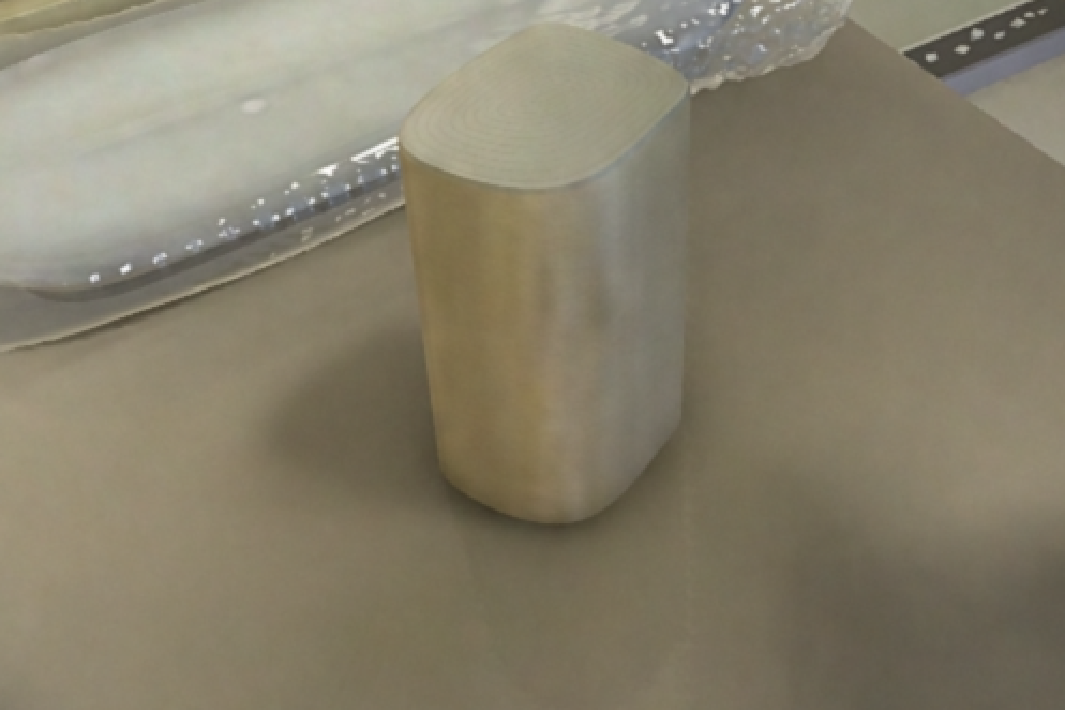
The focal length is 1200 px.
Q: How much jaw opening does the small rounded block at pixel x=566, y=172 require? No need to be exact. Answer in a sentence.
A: The span of the small rounded block at pixel x=566, y=172 from edge to edge is 6 centimeters.
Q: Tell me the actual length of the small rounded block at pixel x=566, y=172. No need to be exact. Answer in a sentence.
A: In real life, the small rounded block at pixel x=566, y=172 is about 11 centimeters long.
